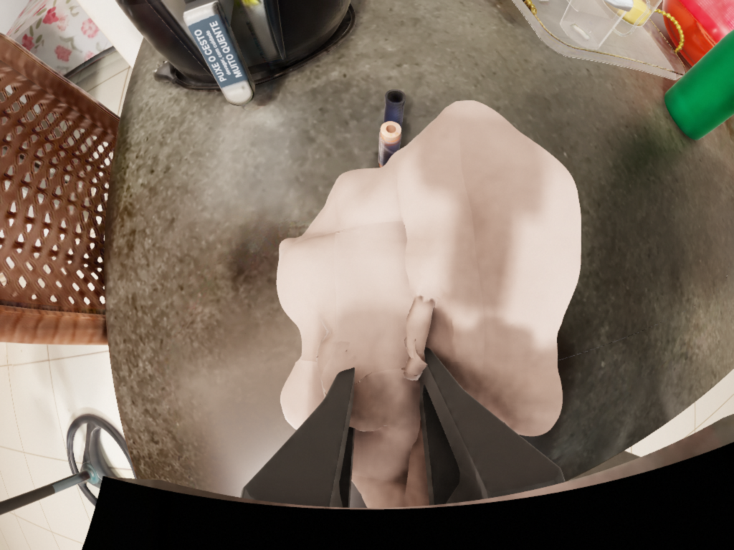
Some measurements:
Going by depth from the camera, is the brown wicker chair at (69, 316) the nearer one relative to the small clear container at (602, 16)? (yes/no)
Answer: yes
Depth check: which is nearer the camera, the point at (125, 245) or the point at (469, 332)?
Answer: the point at (469, 332)
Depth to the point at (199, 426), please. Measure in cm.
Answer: 25.7 cm
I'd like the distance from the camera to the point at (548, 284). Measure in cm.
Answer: 9.9 cm
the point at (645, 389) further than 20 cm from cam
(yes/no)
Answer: yes
